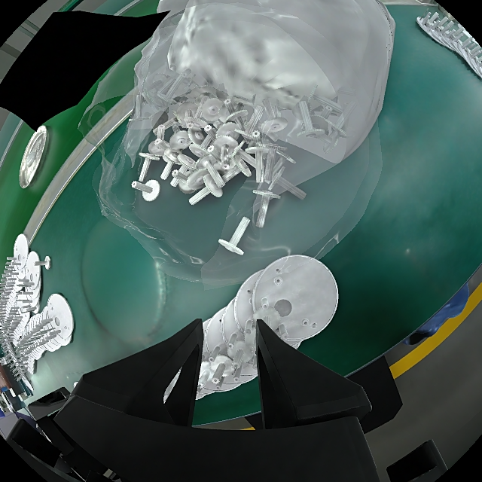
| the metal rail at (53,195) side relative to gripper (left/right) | Left |
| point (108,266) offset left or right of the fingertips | Left 13.7 centimetres |
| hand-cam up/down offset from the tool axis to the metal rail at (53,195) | Up 7.8 centimetres |
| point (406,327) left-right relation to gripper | Right |
